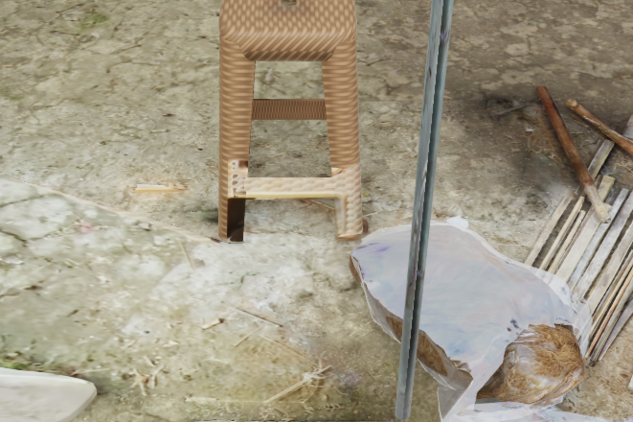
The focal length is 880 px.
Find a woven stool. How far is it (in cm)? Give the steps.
Pixel: (319, 14)
Opposite edges: (219, 106), (357, 106)
Size in the image = 357 - 219 = 138 px
Real size: about 24.3 cm
Distance from the camera = focal length * real size / size in the image = 880 * 24.3 / 138 = 155.0 cm
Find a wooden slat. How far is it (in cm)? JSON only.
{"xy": [627, 310], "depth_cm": 160.3}
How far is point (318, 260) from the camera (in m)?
1.683
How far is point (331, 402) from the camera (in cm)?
142.7
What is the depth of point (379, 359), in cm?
150.1
